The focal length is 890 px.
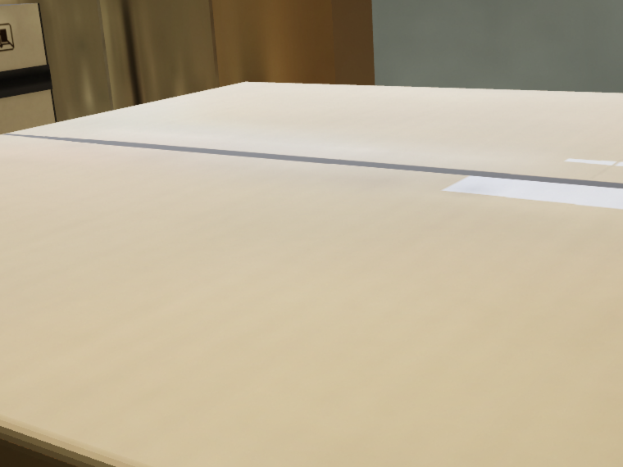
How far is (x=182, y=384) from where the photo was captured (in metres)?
0.12

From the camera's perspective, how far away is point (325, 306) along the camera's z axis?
0.14 metres

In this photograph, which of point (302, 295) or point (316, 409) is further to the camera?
point (302, 295)

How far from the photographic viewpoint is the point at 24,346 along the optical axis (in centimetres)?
13.3

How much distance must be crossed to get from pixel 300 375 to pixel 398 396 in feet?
0.05

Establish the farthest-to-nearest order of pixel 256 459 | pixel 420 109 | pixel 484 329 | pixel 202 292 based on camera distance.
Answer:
1. pixel 420 109
2. pixel 202 292
3. pixel 484 329
4. pixel 256 459

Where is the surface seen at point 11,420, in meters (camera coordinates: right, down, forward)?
(-0.037, 0.023, 0.111)

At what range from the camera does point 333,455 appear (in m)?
0.10

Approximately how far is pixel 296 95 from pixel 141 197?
16.9 cm

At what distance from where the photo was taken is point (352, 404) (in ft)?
0.36

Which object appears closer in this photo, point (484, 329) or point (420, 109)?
point (484, 329)

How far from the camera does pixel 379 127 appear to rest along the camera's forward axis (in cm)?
29.1

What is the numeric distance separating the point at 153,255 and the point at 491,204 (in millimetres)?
73

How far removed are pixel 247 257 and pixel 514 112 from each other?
166 mm

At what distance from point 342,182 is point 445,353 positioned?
104mm

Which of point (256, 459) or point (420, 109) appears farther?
point (420, 109)

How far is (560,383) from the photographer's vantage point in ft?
0.36

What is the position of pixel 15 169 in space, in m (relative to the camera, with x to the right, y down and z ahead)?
(-0.085, -0.019, 0.260)

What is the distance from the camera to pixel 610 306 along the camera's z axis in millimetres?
134

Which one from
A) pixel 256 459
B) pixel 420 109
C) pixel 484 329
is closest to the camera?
pixel 256 459

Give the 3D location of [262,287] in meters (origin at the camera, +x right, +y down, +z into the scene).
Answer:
(-0.008, 0.009, 0.151)

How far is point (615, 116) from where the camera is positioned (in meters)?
0.29

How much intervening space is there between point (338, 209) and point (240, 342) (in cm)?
7.2
